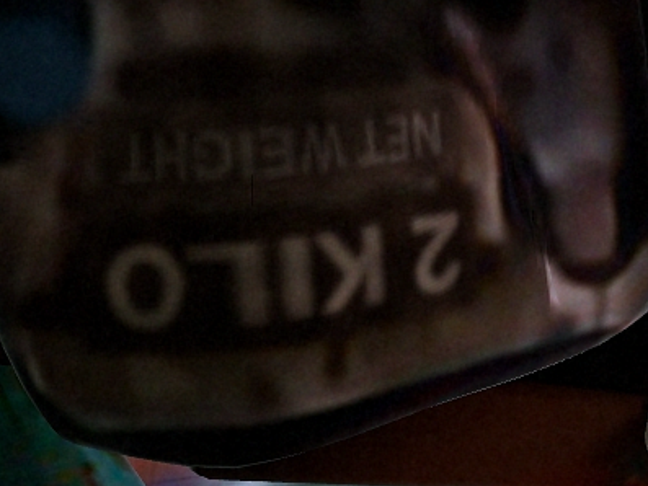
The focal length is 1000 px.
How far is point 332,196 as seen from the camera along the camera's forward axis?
0.135 meters

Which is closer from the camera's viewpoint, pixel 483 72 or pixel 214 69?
pixel 214 69

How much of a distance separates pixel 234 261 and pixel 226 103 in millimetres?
21

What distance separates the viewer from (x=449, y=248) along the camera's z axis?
0.473 ft

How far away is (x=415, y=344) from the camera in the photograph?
0.476 feet

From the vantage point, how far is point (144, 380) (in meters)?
0.135

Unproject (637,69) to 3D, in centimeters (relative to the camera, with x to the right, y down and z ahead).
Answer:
(5.3, -2.9, 16.7)

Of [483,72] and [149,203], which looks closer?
[149,203]

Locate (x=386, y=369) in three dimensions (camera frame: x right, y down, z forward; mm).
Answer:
(9, 18, 143)

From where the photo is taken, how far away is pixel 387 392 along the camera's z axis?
0.145 meters

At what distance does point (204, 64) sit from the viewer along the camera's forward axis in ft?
0.425

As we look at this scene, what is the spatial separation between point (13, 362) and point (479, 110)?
2.99 inches

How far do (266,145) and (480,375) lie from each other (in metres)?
0.052

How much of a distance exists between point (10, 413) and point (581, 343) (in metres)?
0.351

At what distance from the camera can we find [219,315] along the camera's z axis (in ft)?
0.432

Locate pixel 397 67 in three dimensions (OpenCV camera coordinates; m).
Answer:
(0.010, -0.025, 0.140)

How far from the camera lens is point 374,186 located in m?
0.138

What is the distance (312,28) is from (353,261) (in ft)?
0.104

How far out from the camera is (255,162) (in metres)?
0.130

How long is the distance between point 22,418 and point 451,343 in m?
0.352
